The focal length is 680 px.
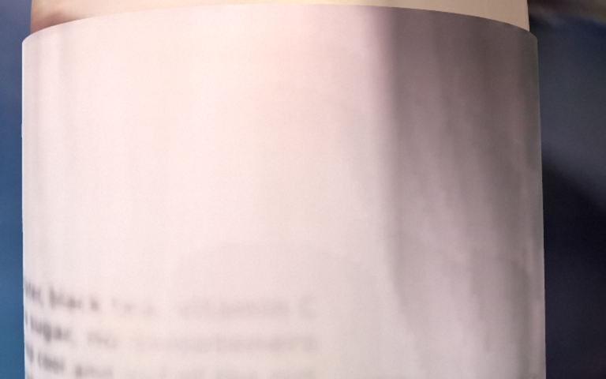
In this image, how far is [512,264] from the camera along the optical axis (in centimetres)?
6.9

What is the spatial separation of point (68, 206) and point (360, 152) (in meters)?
0.029

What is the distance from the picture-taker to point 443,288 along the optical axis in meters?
0.065

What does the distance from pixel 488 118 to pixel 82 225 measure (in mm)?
41

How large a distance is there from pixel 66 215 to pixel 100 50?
0.054 feet

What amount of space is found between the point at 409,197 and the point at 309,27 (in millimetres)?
18

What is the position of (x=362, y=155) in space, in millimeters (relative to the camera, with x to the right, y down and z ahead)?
(5, -3, 62)

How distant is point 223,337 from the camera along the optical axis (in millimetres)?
63

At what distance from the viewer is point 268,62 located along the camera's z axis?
61mm

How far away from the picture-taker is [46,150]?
6.9cm

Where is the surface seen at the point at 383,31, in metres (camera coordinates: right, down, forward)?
(0.007, -0.014, 0.062)

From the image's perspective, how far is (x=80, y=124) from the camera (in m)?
0.066

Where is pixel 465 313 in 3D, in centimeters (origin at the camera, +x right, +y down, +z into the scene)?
(1.6, 1.2, 6.6)

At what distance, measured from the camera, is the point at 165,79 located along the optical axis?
6.2 centimetres

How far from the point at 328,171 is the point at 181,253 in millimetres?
15

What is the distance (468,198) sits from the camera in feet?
0.216

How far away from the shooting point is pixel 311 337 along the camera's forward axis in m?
0.063
